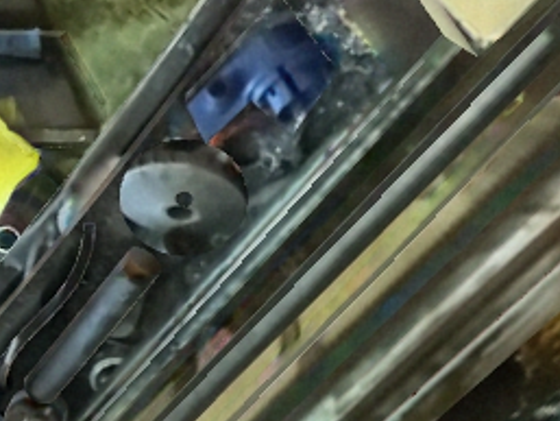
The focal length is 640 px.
Input: How far off is the dark scrap seen at <59, 97> from whoever took this picture, in cm? Round it.
Output: 95 cm, roughly.
Input: From the camera's point of view, is the steel bar seen at <44, 376> more than 90 cm away?
Output: No
Input: Depth of pixel <51, 134> minus depth of pixel <112, 273>, in cm? Round it.
Output: Around 46 cm deeper.
Input: Tell me the distance from the camera to the grey round disc seen at <149, 212>. Report lengths in cm. Round it.
Output: About 51 cm.
Input: From the camera, how far is pixel <77, 59>, in cm? Round it.
Output: 94 cm or so.
